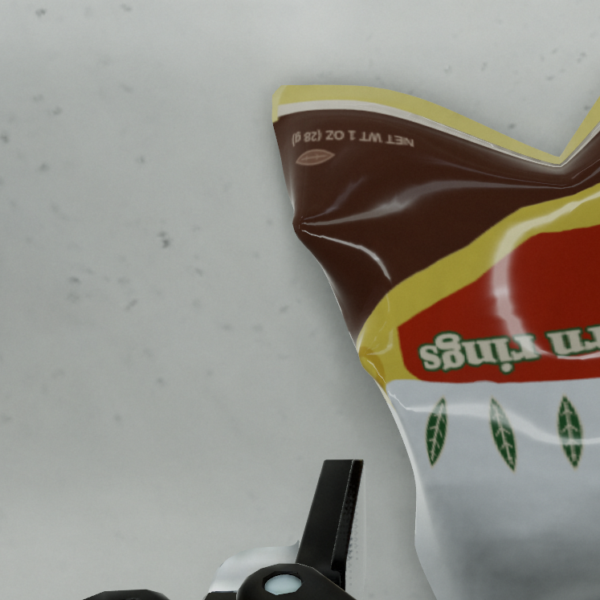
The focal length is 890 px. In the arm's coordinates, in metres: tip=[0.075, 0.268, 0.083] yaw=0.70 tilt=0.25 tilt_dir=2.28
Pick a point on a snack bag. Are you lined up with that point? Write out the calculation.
Snack bag: pixel (550, 295)
Spot straight below the gripper: (583, 470)
Error right in the image ≈ -0.006 m
Error up in the image ≈ 0.035 m
Image right, in the arm's axes = (cos(yaw), sin(yaw)) = (cos(0.70), sin(0.70)) = (0.765, 0.644)
Image up, in the arm's axes = (-sin(yaw), cos(yaw)) = (-0.644, 0.765)
Move = error right * image right + error up * image up = -0.006 * (0.765, 0.644) + 0.035 * (-0.644, 0.765) = (-0.027, 0.023) m
New position = tip + move = (0.075, 0.268) + (-0.027, 0.023) = (0.048, 0.291) m
Length of the move = sqrt((-0.027)^2 + 0.023^2) = 0.035 m
Lined up (within 0.02 m)? 0.035 >= 0.02, so no
